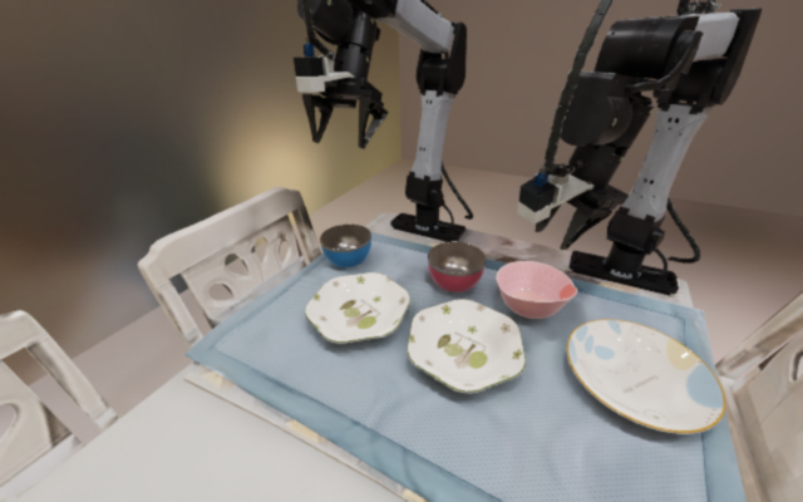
- the pink bowl at pixel (527, 284) real width: 0.13 m.
- the blue bowl at pixel (348, 239) aperture needed: 0.12 m.
- viewer distance to the pink bowl at pixel (527, 284): 0.69 m.
